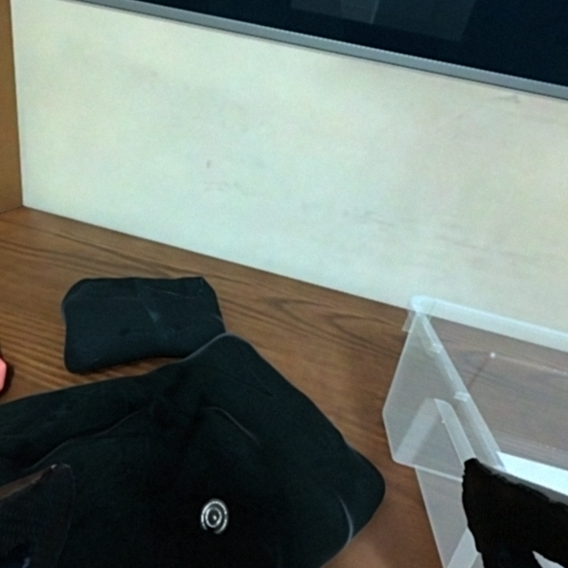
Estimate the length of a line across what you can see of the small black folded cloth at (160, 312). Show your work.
Physical span ≈ 17.7 cm
Edge pixels: (65, 328), (218, 304)
Span in pixels = √((218 - 65)² + (328 - 304)²) = 155 px
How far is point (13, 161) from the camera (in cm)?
61.7
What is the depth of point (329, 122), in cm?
52.0
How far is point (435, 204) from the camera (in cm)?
53.5
